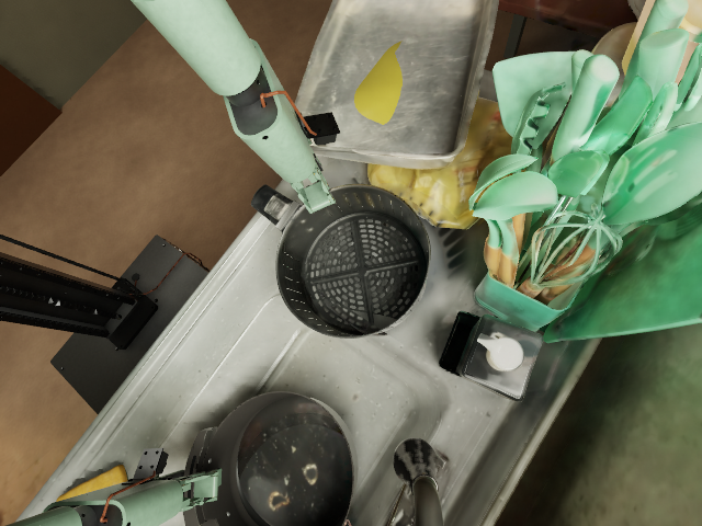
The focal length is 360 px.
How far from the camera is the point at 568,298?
40.4cm

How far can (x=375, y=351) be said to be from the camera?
0.578 m

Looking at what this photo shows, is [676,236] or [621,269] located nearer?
[676,236]

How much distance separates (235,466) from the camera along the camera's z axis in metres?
0.612

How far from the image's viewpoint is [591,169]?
278 mm

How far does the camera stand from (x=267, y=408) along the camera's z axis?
63.4 cm

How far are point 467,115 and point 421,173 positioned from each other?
0.322 feet

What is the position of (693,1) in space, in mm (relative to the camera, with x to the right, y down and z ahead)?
(341, -260, 354)

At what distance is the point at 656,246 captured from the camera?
342 millimetres

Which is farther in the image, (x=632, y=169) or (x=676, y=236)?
(x=676, y=236)

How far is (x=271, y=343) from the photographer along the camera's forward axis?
25.96 inches

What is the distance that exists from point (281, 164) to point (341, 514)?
1.783ft

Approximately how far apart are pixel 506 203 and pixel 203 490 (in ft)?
1.672

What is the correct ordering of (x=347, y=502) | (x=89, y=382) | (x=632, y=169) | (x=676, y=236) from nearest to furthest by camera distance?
(x=632, y=169), (x=676, y=236), (x=347, y=502), (x=89, y=382)

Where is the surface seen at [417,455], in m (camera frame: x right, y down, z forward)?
(0.062, 0.179, 0.332)

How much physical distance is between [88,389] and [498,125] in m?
1.334

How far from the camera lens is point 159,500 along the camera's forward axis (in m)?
0.389
